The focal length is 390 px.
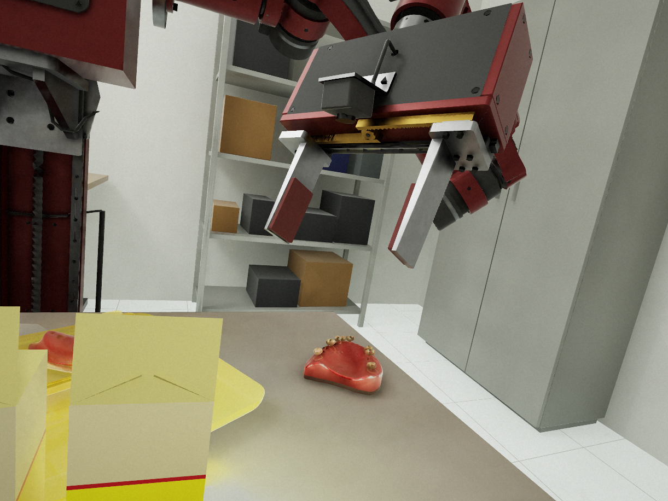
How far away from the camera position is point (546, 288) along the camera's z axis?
63.32 inches

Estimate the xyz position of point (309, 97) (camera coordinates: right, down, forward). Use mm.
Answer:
(-18, -114, 288)

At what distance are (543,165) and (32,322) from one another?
1.804m

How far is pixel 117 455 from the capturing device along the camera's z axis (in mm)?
159

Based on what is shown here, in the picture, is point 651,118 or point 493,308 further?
point 493,308

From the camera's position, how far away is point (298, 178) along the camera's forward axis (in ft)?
0.922

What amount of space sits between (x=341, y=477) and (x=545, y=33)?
80.39 inches

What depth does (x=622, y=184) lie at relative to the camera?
144.1 centimetres

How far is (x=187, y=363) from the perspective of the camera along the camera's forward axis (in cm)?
16.0

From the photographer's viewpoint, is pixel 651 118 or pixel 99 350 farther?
pixel 651 118

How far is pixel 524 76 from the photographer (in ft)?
0.783

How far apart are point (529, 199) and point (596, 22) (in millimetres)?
719

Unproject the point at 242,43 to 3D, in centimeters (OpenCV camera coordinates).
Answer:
(-44.3, -100.5, 188.0)

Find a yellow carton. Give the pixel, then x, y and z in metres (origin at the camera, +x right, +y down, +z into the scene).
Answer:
(158, 449), at (-0.073, 0.083, 0.164)

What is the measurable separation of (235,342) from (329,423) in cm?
17.2

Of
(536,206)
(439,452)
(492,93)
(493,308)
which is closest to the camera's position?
(492,93)

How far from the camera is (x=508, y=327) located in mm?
1776

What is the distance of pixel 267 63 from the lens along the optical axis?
1.947 meters
